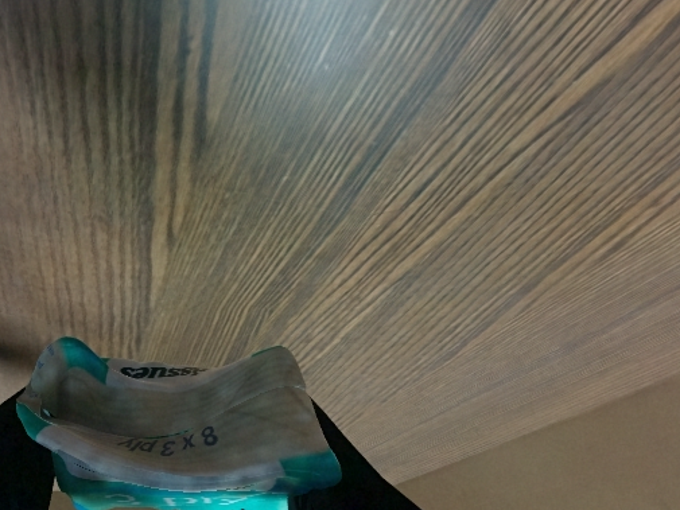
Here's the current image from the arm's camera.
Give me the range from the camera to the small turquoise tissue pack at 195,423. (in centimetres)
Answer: around 6.4cm
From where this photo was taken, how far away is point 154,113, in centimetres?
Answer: around 16.8cm
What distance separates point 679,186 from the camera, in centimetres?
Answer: around 30.4cm
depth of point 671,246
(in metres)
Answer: around 0.355m
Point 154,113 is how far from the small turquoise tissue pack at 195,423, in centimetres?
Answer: around 15.3cm
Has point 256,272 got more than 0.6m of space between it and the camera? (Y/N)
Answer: N
